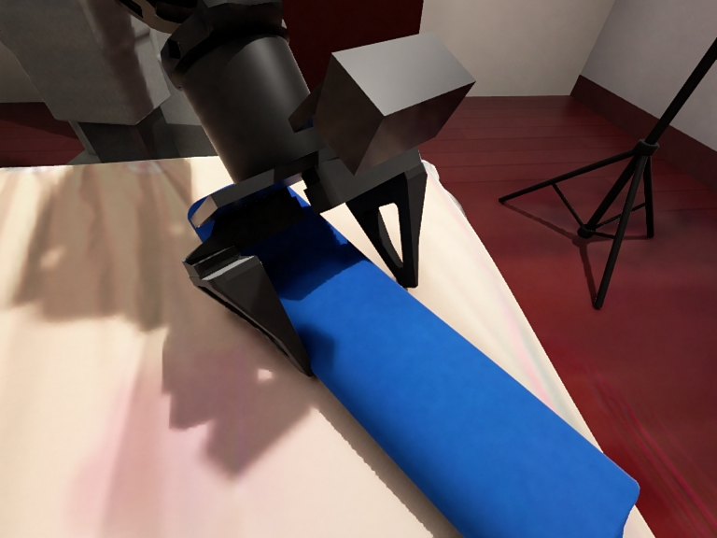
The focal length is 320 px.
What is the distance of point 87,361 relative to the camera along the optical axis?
0.185 m

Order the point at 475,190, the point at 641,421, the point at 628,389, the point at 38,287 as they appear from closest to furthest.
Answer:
the point at 38,287
the point at 641,421
the point at 628,389
the point at 475,190

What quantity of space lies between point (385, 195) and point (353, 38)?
4.128 ft

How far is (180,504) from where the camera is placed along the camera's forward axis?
14.0cm

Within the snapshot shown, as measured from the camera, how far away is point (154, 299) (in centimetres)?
21.6

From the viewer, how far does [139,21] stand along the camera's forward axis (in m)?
0.611

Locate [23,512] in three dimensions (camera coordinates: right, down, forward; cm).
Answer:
(-14.3, 10.4, 13.8)

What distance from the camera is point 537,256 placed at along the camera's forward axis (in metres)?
1.009

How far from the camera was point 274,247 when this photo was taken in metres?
0.206

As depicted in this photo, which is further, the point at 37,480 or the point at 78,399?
the point at 78,399

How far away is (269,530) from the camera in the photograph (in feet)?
0.444

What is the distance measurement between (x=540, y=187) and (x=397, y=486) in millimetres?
1137

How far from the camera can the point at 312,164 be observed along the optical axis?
149mm

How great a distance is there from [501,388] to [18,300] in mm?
301

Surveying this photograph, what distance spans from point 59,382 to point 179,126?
80.1cm

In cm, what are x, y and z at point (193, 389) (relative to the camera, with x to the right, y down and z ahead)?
(-8.9, 6.5, 17.5)

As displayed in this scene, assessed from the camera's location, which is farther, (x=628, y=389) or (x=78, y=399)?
(x=628, y=389)
